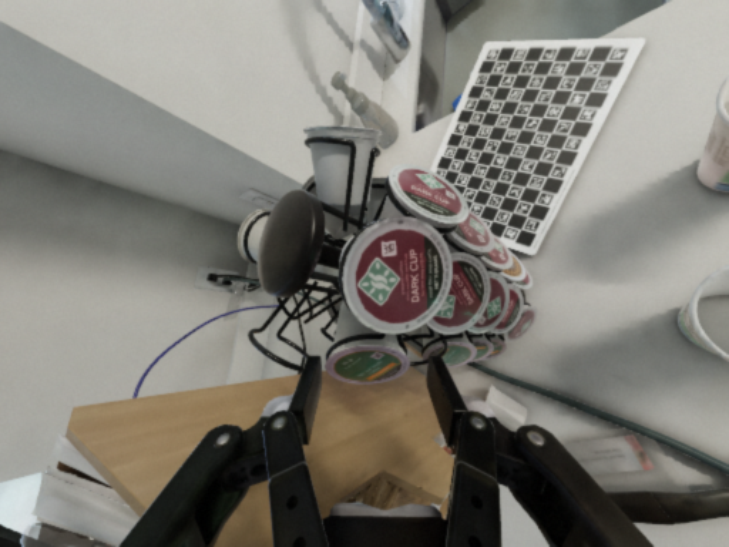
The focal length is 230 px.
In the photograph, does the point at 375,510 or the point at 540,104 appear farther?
the point at 540,104

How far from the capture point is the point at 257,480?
87 millimetres

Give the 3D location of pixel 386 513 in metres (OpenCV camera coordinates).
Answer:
(0.006, 0.069, 0.066)

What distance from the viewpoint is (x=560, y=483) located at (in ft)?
0.232

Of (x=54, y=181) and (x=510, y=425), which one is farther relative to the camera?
(x=54, y=181)

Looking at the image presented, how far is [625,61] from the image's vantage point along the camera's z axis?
29.9 centimetres

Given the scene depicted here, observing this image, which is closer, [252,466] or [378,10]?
[252,466]

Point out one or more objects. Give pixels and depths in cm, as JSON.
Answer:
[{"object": "checkerboard board", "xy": [521, 167], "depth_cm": 34.2}, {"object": "coffee pod carousel", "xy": [294, 242], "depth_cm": 12.2}]

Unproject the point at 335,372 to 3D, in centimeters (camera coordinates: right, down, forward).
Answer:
(-1.8, 6.0, 14.0)

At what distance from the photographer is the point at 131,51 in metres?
0.290

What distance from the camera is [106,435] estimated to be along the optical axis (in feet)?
0.481

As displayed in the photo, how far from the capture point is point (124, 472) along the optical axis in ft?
0.435

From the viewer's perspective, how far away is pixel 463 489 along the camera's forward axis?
0.065 meters

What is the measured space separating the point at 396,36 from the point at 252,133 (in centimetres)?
46.1

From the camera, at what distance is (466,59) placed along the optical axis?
678 millimetres

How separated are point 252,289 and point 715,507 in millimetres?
886

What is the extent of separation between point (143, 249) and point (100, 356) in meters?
0.269

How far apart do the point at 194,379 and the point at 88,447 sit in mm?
666
